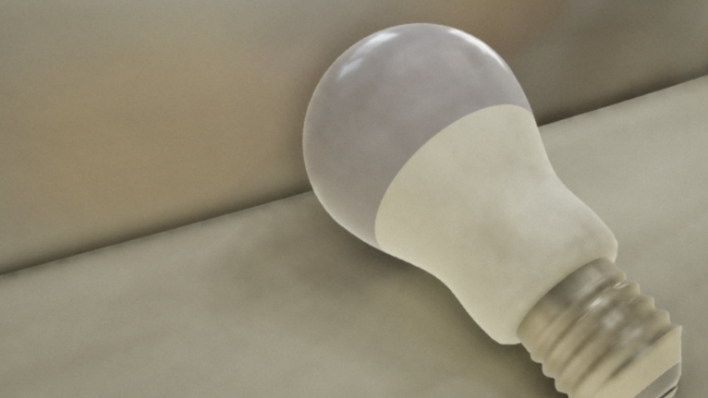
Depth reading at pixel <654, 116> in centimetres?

25 cm

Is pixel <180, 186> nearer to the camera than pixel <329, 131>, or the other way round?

pixel <329, 131>

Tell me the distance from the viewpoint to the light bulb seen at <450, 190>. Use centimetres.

11 cm

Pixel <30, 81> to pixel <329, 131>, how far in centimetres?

6 cm

